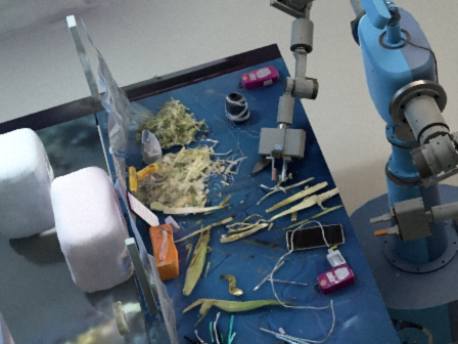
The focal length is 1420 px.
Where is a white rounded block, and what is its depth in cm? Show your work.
Location: (85, 210)
Endpoints: (72, 172), (110, 287)
Apparent size = sqrt((110 - 72)^2 + (287 - 172)^2) = 121 px
Physical size: about 36.0 cm
Distance = focal length * physical size / apparent size = 1420 * 36.0 / 121 = 422.5 cm
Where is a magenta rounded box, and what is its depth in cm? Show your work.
Location: (256, 81)
Endpoints: (239, 84), (277, 72)
Apparent size = sqrt((277 - 239)^2 + (84 - 72)^2) = 40 px
Physical size: about 13.8 cm
Distance = focal length * physical size / apparent size = 1420 * 13.8 / 40 = 489.9 cm
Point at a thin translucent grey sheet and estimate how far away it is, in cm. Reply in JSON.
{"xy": [123, 109], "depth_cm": 474.1}
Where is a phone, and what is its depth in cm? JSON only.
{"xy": [137, 208], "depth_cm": 430.6}
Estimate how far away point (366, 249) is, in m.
4.734
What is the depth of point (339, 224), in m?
4.246
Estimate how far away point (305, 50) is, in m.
4.504
